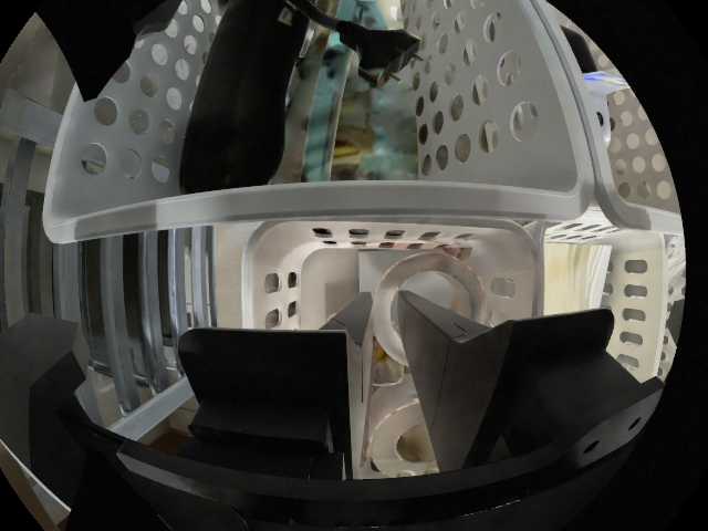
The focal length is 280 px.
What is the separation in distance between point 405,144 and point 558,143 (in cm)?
10.2

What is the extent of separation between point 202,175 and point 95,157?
0.308 metres

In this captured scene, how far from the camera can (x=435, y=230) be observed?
112 millimetres

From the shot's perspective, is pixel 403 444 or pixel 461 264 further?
pixel 403 444

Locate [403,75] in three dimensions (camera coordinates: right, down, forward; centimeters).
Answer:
(3.1, -12.0, 14.7)

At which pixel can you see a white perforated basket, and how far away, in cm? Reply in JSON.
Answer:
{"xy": [537, 194], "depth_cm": 5.7}

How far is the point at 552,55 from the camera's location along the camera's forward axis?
5.6 centimetres

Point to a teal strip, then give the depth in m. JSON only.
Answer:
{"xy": [329, 72], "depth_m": 0.133}

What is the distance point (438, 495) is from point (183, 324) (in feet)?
2.012

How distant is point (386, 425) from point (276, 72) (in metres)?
0.202

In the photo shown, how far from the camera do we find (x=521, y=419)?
0.121 feet

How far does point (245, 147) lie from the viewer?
0.124m

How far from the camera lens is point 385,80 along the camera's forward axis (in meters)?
0.112

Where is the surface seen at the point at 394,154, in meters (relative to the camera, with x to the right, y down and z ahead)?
(0.024, -0.066, 0.156)

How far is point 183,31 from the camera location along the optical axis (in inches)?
4.28

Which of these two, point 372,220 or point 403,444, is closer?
point 372,220

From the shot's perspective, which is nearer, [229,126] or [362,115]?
[229,126]

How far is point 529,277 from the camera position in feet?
0.341

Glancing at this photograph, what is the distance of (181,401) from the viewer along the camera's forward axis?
1.403ft
